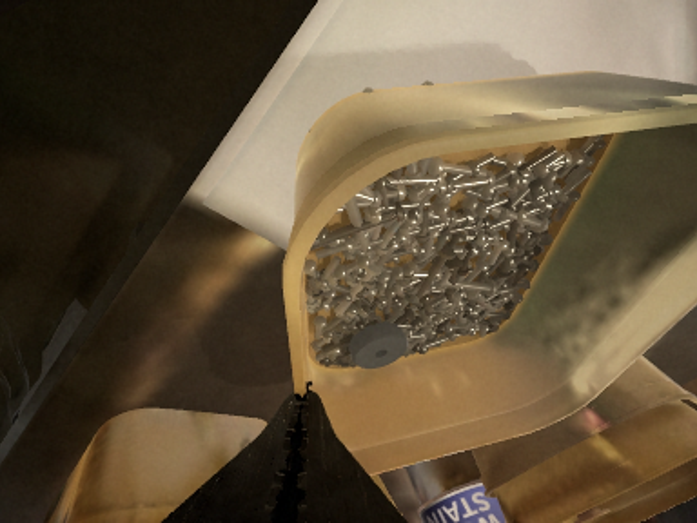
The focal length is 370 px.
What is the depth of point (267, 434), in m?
0.091
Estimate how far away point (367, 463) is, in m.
0.193
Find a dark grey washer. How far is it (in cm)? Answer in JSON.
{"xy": [385, 342], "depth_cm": 18.9}
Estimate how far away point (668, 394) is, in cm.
25.5
